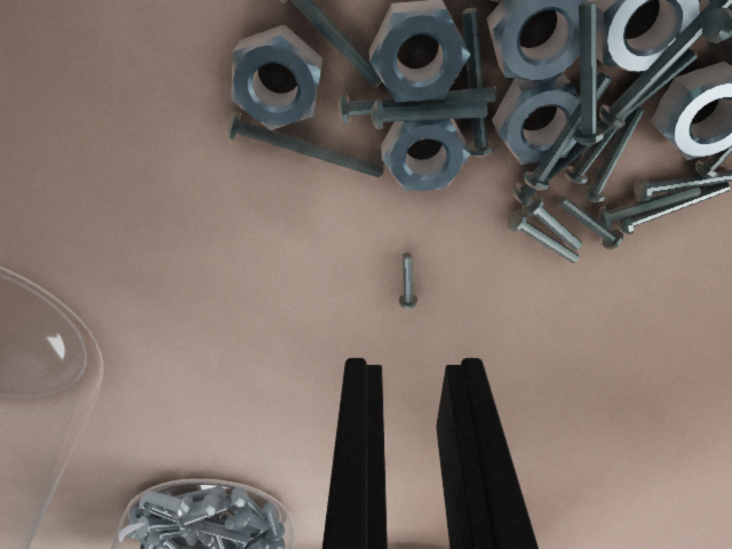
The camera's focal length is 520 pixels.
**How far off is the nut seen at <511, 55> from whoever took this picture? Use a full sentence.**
From the viewpoint of this photo, the nut seen at <511, 55> is 0.104 m away.

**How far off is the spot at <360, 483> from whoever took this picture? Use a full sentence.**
Looking through the camera, the spot at <360, 483> is about 0.082 m away.

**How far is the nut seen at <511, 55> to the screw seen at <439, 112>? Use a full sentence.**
Measured in 3D, the distance from the nut seen at <511, 55> to the screw seen at <439, 112> is 0.018 m.

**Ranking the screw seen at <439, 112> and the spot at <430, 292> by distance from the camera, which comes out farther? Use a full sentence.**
Comparing the screw seen at <439, 112> with the spot at <430, 292>, the object at greater depth is the spot at <430, 292>.

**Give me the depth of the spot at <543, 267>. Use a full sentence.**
The camera sees the spot at <543, 267> at a depth of 0.154 m.

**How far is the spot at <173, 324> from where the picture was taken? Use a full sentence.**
The photo places the spot at <173, 324> at a depth of 0.169 m.

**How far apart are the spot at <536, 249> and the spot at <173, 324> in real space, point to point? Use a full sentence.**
The segment joining the spot at <536, 249> and the spot at <173, 324> has a length of 0.116 m.

